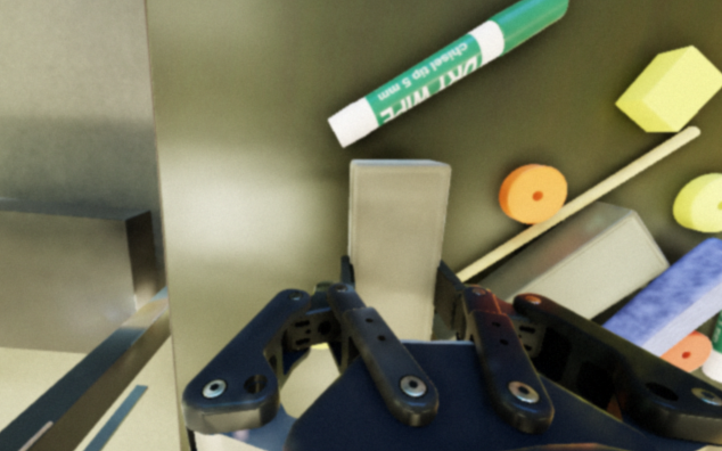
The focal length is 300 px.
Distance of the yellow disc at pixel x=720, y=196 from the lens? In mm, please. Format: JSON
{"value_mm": 191}

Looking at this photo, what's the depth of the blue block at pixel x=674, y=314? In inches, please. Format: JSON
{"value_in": 6.8}

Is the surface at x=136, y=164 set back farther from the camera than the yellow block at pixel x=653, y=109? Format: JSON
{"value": true}

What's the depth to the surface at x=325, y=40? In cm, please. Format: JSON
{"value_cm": 15.8}

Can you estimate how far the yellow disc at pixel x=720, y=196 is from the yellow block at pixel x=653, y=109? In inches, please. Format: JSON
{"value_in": 2.9}

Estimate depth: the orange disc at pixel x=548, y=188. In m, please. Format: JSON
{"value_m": 0.180}

